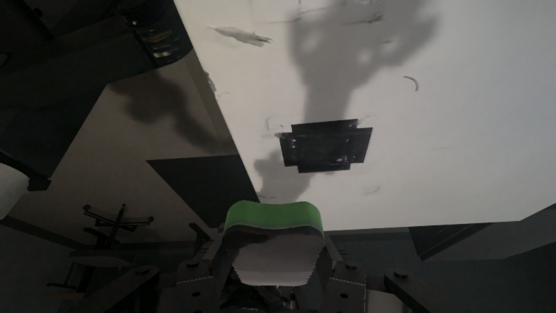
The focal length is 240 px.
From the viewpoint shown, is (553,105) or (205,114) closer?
(553,105)

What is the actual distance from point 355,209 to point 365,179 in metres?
0.173

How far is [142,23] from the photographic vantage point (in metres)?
0.455

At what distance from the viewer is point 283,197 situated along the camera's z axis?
603 mm

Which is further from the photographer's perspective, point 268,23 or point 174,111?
point 174,111

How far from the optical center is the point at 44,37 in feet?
1.884

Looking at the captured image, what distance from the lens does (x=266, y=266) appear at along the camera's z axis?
0.149 meters

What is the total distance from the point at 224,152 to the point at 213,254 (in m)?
1.624

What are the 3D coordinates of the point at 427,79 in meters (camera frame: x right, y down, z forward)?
(0.196, -0.101, 0.317)

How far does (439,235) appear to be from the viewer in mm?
1302

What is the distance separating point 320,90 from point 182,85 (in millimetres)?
1083

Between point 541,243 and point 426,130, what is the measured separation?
1.457m

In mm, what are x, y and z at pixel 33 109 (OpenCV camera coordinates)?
(-578, -112, 572)

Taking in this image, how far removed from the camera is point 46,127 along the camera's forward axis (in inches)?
23.93

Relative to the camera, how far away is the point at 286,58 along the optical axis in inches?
11.39

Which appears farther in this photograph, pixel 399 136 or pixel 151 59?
pixel 151 59

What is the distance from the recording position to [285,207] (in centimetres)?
12.4
